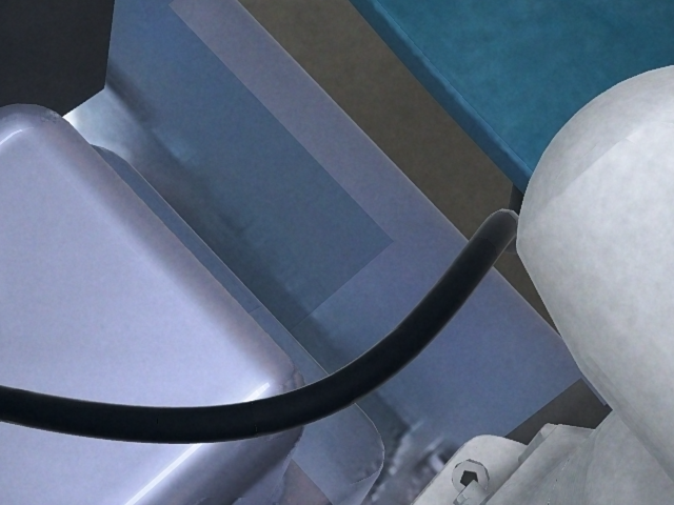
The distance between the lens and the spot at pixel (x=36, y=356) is 109 cm.
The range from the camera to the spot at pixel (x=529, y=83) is 119 cm.
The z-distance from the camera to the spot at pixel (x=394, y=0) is 120 cm.
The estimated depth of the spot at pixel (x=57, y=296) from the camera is 110 cm.
